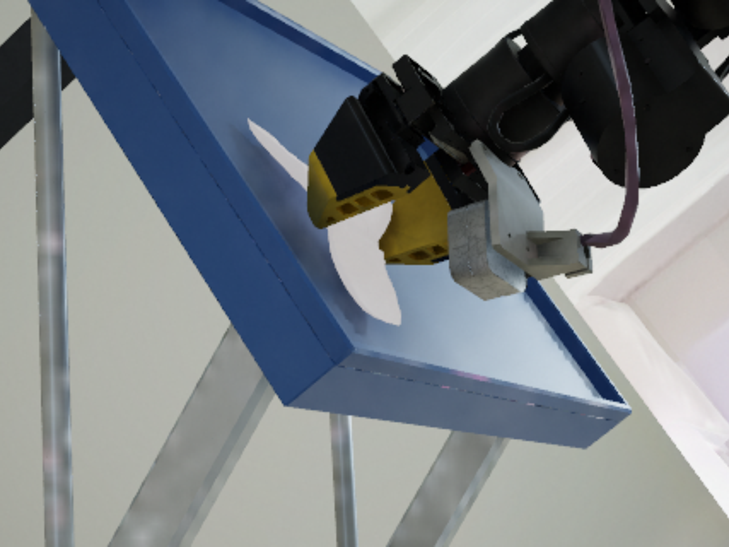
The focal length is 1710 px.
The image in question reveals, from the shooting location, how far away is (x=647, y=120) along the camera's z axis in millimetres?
838

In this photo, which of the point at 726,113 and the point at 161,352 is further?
the point at 161,352

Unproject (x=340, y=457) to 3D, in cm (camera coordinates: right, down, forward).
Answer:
(-1.7, 13.4, 125.2)

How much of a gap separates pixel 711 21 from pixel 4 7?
1.155 meters

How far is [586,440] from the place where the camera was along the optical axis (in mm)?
1251

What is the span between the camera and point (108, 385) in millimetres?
1763

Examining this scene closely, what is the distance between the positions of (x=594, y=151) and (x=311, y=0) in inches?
36.10

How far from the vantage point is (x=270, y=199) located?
36.83 inches

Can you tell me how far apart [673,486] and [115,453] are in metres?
0.582

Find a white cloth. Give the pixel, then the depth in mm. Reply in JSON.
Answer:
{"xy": [362, 264], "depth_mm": 954}

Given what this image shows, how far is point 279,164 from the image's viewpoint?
995 millimetres

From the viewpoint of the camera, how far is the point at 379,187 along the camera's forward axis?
90.6cm

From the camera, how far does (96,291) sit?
178.6 centimetres

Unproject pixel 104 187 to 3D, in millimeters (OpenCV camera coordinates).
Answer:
(-273, -91, 1799)

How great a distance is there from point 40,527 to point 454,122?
100.3cm

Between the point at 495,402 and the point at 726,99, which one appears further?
the point at 495,402

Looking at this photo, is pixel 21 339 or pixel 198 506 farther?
pixel 21 339

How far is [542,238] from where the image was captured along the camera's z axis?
0.901 m
